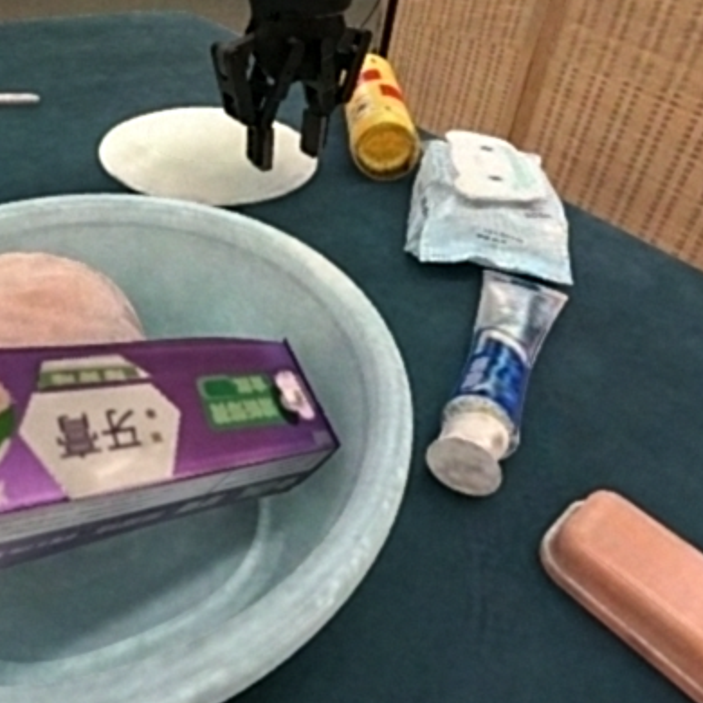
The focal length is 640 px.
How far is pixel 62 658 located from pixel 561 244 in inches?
15.32

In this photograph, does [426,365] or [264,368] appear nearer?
[264,368]

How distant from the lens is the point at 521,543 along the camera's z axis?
33.0 cm

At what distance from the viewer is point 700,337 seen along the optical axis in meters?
0.48

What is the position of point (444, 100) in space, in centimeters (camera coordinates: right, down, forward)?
(21.1, -59.2, 145.1)

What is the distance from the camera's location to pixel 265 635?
0.19 metres

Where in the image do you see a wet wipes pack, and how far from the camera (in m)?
(498, 224), 0.474 m

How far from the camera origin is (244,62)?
1.330 feet

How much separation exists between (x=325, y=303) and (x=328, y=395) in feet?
0.14

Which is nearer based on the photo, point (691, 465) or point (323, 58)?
point (691, 465)

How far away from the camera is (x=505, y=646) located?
0.962ft

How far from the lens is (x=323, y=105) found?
48.0 cm

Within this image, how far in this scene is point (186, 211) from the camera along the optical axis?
33.6 cm

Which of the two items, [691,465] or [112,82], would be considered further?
[112,82]

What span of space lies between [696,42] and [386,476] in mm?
1049

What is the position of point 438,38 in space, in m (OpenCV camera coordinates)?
(0.198, -0.722, 1.403)

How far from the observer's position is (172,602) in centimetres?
27.0

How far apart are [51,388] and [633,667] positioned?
25.0cm

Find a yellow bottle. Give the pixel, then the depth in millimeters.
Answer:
(375, 127), 541 millimeters
